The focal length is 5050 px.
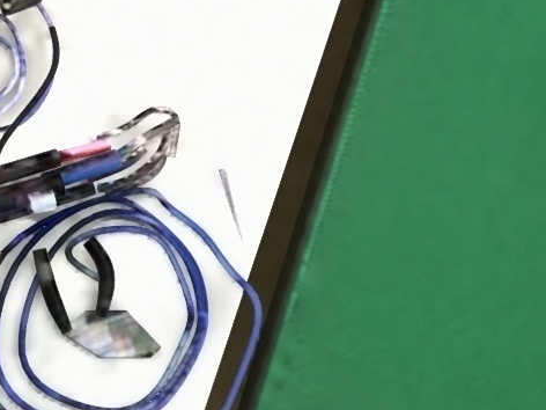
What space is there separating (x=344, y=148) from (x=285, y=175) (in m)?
0.754

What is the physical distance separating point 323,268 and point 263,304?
0.749 m

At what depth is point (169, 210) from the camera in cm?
426.6

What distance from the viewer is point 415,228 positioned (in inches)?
167.79

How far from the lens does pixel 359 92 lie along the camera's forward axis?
428.2cm

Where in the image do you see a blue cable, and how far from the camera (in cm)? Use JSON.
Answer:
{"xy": [156, 400], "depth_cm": 423.1}

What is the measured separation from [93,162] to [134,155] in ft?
0.129

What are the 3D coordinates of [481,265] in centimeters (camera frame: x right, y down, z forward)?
(17.6, 5.1, 426.0)

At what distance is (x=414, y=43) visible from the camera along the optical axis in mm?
4296

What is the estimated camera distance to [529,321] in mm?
4254

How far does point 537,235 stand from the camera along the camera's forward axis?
4270 millimetres

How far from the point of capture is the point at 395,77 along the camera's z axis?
14.069 feet

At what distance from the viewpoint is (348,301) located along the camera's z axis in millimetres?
4243

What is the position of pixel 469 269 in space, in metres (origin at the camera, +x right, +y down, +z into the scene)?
(0.165, 0.054, 4.258)
